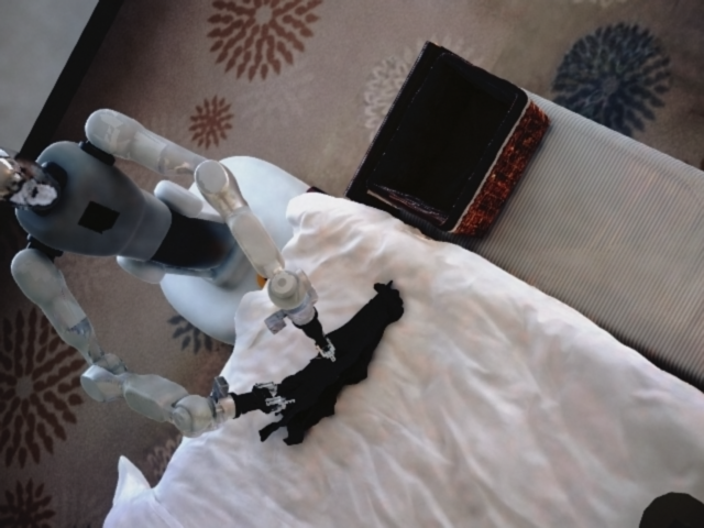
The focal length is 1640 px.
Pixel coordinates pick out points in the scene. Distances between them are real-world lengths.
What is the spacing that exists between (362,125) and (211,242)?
80.6 cm

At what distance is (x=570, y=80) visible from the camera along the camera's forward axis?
16.187 ft

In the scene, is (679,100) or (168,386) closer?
(168,386)

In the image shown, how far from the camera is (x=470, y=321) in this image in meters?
4.205

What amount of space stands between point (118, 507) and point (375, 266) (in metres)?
1.059

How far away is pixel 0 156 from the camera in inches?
158.79

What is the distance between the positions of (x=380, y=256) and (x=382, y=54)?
45.34 inches

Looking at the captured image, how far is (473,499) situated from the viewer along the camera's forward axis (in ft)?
13.471

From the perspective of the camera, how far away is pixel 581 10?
496.8 centimetres

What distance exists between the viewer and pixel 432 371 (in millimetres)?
4259

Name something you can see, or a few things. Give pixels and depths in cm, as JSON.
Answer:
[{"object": "rectangular basket", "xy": [484, 142], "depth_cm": 451.4}]

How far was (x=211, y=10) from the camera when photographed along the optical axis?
5.763 metres

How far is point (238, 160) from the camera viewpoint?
5228 millimetres

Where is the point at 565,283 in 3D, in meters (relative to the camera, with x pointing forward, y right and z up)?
(4.295, 0.561, -0.050)

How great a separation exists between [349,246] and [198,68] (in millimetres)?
1528

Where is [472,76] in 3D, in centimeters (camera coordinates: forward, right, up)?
(438.8, 32.2, 50.2)

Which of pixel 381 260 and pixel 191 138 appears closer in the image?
pixel 381 260

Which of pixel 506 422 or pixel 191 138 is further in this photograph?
pixel 191 138
